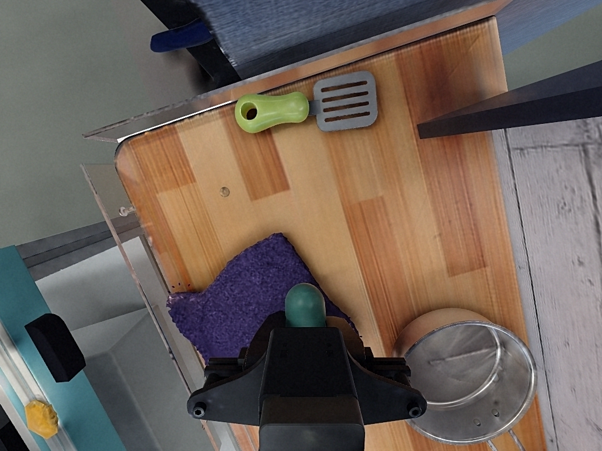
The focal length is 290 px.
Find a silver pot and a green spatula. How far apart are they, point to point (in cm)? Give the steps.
Silver pot: pixel (472, 377), depth: about 23.1 cm
Green spatula: pixel (283, 112), depth: about 17.6 cm
Gap across the image: about 24.0 cm
Depth gap = 23.1 - 17.6 = 5.5 cm
Total distance = sqrt(gap across the image^2 + depth gap^2) = sqrt(24.0^2 + 5.5^2) = 24.6 cm
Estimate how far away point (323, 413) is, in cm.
7.7
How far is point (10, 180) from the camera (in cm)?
71.6
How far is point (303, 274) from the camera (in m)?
0.203
